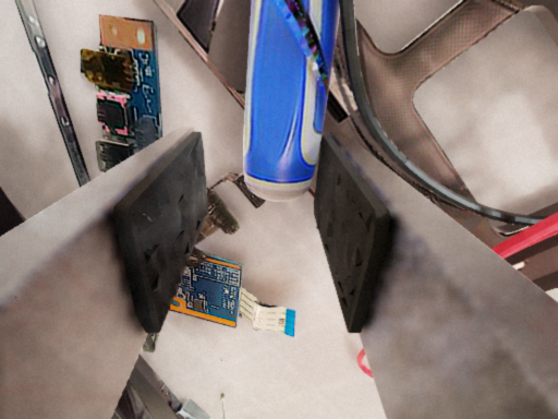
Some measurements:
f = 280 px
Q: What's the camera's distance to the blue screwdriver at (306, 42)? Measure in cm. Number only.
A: 6
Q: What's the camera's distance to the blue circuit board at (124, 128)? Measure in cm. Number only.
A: 10
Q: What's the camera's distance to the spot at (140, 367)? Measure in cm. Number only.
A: 18
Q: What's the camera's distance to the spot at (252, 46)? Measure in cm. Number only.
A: 6
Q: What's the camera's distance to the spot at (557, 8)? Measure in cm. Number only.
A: 6
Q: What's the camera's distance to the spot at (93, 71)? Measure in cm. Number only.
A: 9
